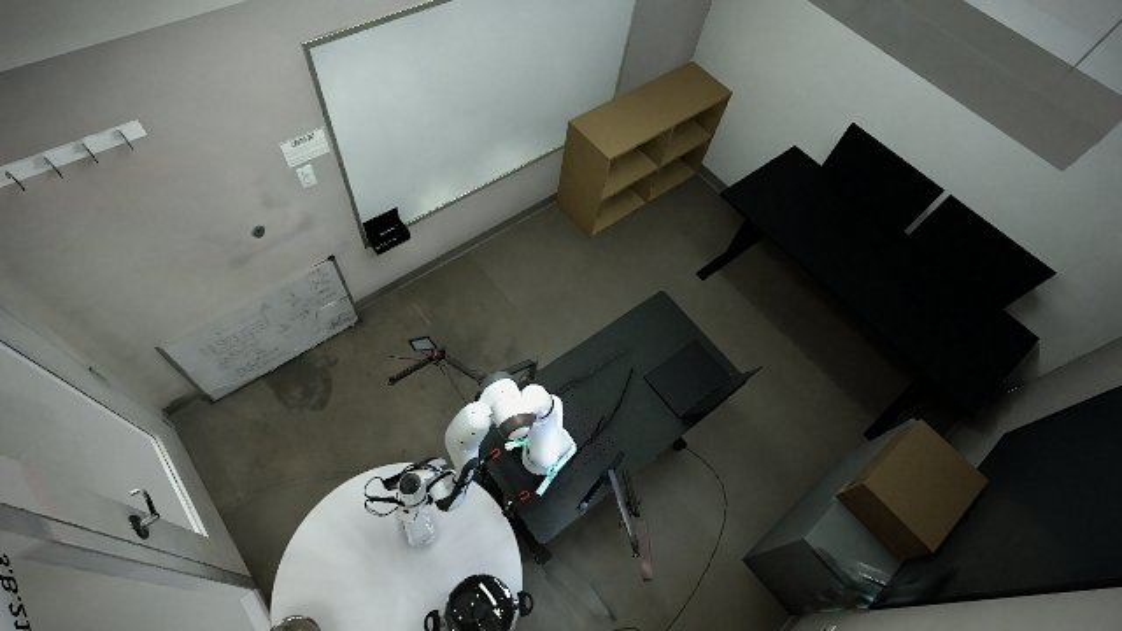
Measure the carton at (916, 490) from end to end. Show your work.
True span ≈ 49.0 cm
Opposite edges: (880, 531), (955, 448)
Apparent span = √((955 - 880)² + (531 - 448)²) = 112 px
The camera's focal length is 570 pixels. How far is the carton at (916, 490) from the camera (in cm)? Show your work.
Depth = focal length × true span / apparent span = 570 × 49.0 / 112 = 249.4 cm
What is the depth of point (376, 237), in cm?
308.0
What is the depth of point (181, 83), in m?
1.887
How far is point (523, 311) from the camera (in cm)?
362.0
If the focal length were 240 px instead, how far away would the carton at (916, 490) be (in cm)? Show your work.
Depth = focal length × true span / apparent span = 240 × 49.0 / 112 = 105.0 cm
